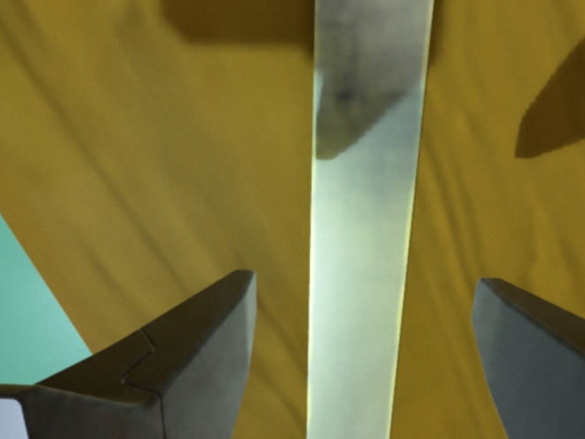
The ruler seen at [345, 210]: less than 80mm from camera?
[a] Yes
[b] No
b
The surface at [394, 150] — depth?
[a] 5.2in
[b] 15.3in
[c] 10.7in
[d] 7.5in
a
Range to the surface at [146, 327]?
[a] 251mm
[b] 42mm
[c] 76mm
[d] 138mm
c
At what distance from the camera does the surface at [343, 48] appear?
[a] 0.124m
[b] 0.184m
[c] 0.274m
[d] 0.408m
a
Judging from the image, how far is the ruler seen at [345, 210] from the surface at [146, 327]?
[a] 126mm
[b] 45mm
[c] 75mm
c
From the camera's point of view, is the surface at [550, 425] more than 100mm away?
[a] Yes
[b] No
b
